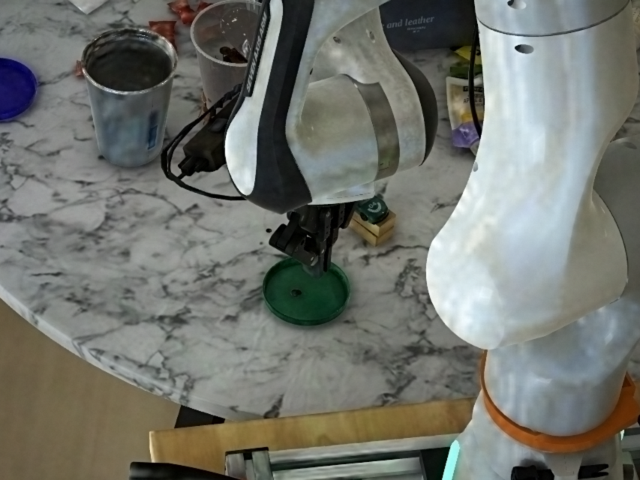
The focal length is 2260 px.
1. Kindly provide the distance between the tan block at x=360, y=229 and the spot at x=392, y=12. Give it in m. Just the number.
0.27
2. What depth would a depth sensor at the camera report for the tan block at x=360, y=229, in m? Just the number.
2.27
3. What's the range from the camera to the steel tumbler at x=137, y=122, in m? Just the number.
2.26
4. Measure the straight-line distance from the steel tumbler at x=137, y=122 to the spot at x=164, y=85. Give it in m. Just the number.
0.05
